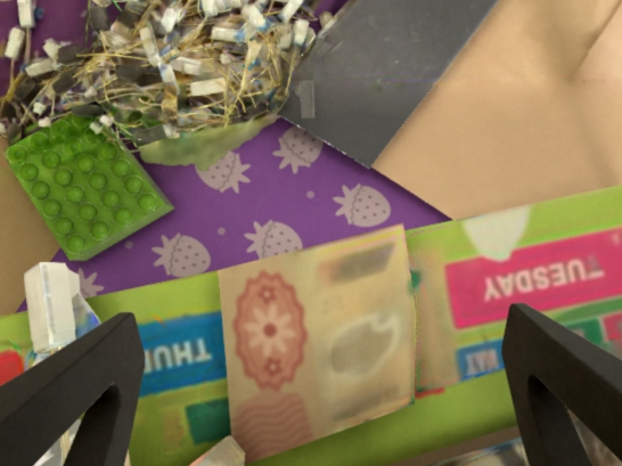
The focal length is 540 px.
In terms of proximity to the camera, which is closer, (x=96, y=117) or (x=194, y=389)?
(x=194, y=389)

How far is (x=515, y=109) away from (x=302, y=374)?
1.161 feet

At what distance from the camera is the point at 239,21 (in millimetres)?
456

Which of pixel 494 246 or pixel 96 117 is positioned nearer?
pixel 494 246

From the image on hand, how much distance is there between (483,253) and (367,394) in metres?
0.064

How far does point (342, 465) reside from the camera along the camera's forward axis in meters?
0.186

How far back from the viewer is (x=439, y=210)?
0.443 m

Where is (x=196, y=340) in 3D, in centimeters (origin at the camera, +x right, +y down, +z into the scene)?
(-4.0, 3.7, 18.9)

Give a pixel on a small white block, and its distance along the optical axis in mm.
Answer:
(50, 328), 160 mm

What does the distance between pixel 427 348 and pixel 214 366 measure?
2.92 inches

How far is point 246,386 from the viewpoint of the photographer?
18.4 cm

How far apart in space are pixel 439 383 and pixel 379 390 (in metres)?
0.021

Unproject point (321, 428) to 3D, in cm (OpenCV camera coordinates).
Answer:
(0.4, 6.6, 18.3)

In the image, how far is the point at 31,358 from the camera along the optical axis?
0.189 metres

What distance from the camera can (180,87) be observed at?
431 millimetres

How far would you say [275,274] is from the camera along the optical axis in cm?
18.7

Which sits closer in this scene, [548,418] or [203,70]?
[548,418]

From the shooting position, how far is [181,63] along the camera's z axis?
0.418 m
